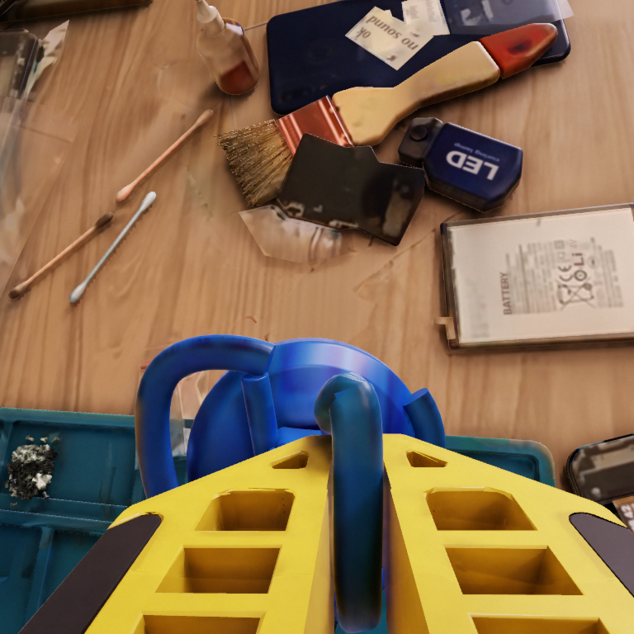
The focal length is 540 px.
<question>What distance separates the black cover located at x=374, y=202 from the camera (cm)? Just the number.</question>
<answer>25.9</answer>
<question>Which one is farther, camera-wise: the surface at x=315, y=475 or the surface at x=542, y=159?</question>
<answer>surface at x=542, y=159</answer>
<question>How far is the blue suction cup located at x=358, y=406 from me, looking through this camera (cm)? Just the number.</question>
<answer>7.5</answer>
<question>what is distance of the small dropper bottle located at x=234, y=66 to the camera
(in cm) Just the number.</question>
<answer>28.4</answer>
